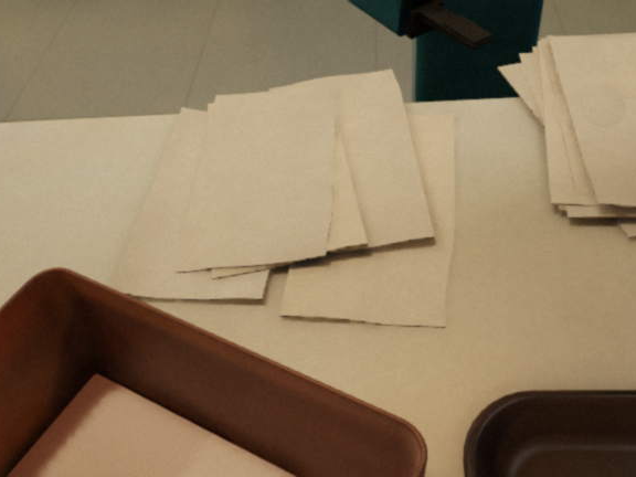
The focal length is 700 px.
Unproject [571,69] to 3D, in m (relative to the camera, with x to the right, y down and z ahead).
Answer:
(0.200, -0.134, 0.558)

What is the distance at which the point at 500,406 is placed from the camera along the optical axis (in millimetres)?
354

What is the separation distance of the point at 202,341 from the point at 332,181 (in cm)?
21.7

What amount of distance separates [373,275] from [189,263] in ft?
0.405

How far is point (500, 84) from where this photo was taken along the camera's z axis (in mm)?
868

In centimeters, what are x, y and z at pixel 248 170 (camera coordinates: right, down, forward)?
(-5.2, -5.1, 52.1)

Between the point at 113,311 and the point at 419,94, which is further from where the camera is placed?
the point at 419,94

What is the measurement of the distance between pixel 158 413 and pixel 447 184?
253 millimetres

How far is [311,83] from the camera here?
597 mm

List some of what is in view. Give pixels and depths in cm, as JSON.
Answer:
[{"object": "white paper towel", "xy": [614, 146], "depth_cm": 49.6}]

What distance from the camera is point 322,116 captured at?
0.560 metres

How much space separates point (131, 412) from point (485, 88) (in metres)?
0.650

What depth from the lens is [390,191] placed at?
1.607 ft

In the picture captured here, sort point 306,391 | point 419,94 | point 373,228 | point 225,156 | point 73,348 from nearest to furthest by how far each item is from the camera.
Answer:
point 306,391 → point 73,348 → point 373,228 → point 225,156 → point 419,94

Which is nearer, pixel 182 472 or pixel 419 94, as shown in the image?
pixel 182 472

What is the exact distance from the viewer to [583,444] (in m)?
0.355

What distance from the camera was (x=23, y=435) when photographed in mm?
361

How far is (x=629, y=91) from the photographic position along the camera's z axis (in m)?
0.534
